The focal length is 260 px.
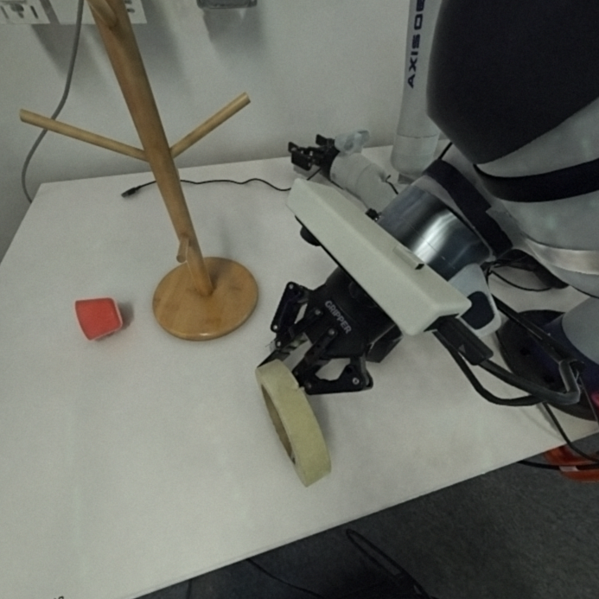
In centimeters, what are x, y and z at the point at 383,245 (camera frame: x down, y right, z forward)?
(-2.9, 4.5, 15.3)

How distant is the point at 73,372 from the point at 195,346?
15.9 cm

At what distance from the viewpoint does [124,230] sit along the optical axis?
1.649 ft

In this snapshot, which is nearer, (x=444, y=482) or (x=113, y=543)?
(x=113, y=543)

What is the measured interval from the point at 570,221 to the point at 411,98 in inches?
16.35

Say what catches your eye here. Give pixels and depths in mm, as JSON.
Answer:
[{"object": "orange-red cup", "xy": [103, 319], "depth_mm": 331}]

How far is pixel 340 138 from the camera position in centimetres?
55.4

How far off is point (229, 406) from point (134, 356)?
0.505 ft

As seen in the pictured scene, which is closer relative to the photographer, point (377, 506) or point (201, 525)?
point (201, 525)

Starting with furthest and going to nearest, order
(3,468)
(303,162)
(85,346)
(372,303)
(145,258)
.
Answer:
(303,162), (145,258), (85,346), (3,468), (372,303)

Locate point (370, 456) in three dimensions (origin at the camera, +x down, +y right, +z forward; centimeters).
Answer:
(17.9, 7.6, 29.6)

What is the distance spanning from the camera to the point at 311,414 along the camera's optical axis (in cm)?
21.0

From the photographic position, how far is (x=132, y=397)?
311mm

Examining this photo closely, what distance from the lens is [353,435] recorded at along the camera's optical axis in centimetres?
30.8

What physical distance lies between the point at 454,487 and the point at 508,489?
18.4 cm

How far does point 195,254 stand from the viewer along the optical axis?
33.4cm

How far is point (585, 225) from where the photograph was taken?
0.378ft

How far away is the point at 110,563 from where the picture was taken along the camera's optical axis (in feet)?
0.722
